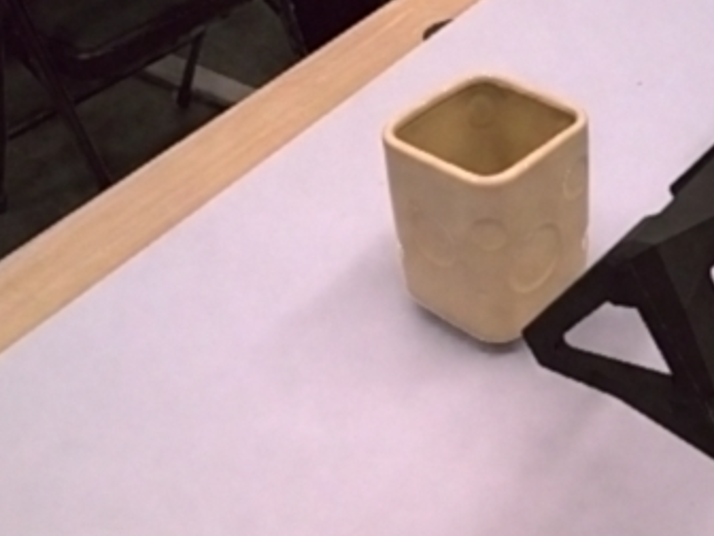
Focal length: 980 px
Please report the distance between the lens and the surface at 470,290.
483 mm
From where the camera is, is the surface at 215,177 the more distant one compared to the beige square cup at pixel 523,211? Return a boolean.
True
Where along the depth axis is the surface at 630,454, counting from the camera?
447 mm
